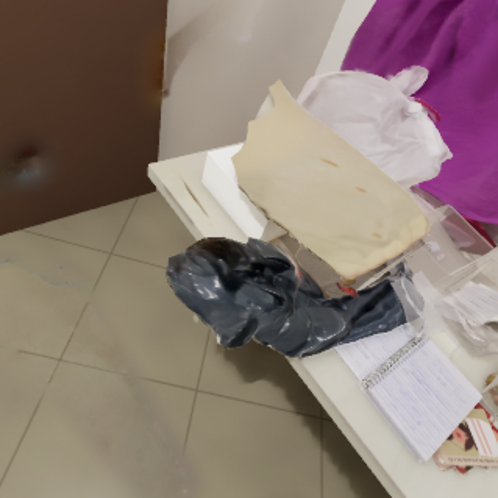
The true width of the beige sheet near column 352, row 202 is 13.1 centimeters.
From the spiral notebook near column 409, row 400 to the beige sheet near column 352, row 202 it is 26.2 centimeters.
